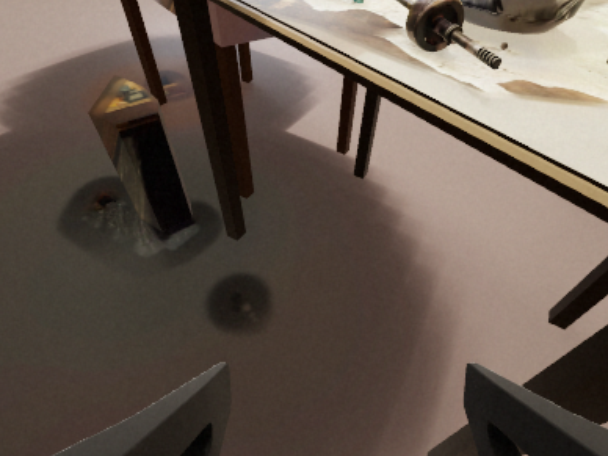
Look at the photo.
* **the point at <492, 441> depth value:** 0.083 m
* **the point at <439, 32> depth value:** 0.260 m
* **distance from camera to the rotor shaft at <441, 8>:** 0.259 m
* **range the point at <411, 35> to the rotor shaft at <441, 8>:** 0.031 m
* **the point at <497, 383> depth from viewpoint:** 0.078 m
